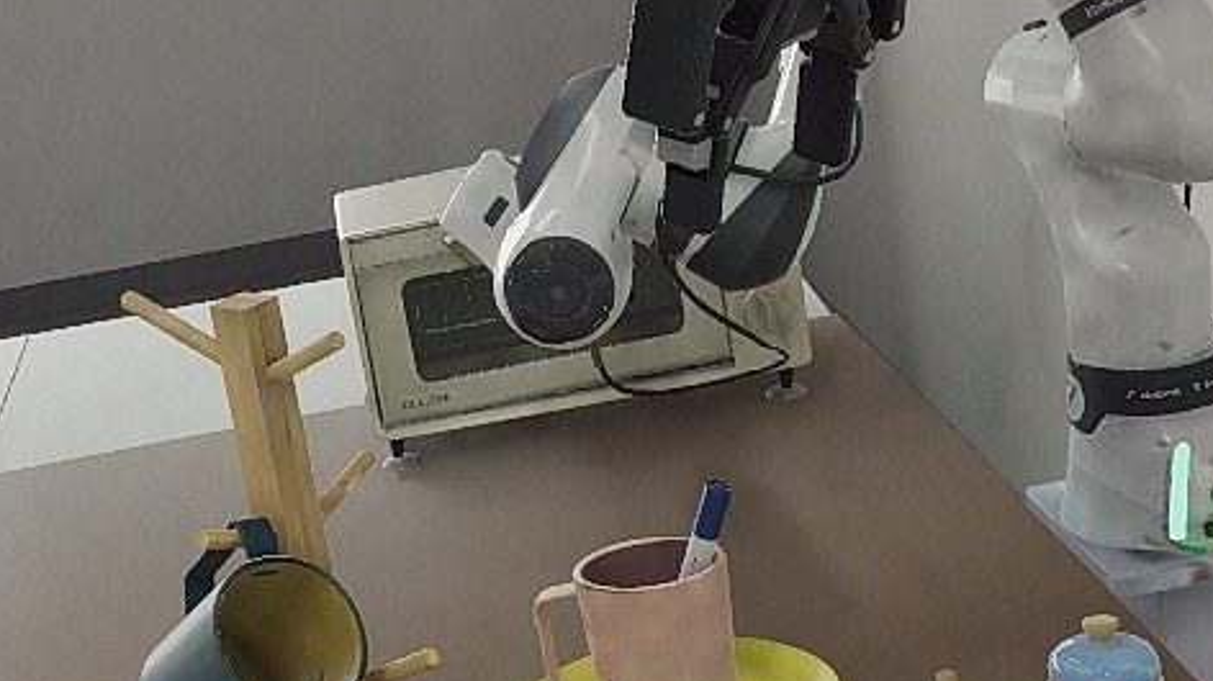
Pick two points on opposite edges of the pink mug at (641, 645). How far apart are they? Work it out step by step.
True size ≈ 11.2 cm
Endpoints: (542, 655), (734, 637)
Apparent size = sqrt((734 - 542)^2 + (655 - 637)^2) = 193 px
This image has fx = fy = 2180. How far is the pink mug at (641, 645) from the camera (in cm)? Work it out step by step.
Distance from the camera = focal length * true size / apparent size = 2180 * 11.2 / 193 = 126.5 cm
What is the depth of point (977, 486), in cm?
155.7
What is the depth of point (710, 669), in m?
1.197
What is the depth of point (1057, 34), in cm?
163.6
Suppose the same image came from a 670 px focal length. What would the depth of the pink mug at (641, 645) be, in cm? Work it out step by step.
Distance from the camera = focal length * true size / apparent size = 670 * 11.2 / 193 = 38.9 cm
